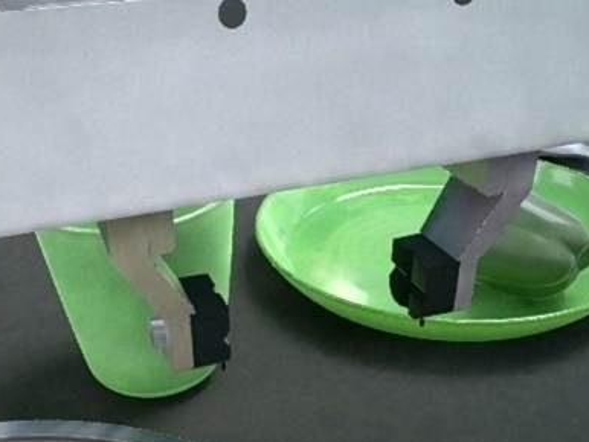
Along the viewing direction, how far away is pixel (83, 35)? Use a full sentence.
Along the camera's viewing axis, pixel (83, 35) is 11.7 cm out.
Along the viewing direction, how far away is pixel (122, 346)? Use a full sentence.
Along the camera's viewing axis, pixel (122, 346) is 24.9 cm out.
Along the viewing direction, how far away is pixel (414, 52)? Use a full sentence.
Along the camera's viewing axis, pixel (414, 52) is 14.2 cm out.
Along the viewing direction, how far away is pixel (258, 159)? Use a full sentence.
Along the camera's viewing axis, pixel (258, 159) is 13.7 cm out.
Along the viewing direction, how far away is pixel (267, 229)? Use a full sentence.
Along the camera's viewing axis, pixel (267, 229) is 36.8 cm out.
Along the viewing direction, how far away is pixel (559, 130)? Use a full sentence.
Along the camera's viewing axis, pixel (559, 130) is 16.4 cm out.
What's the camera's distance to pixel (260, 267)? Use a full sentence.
From where the picture was taken, pixel (260, 267) is about 36.5 cm away.
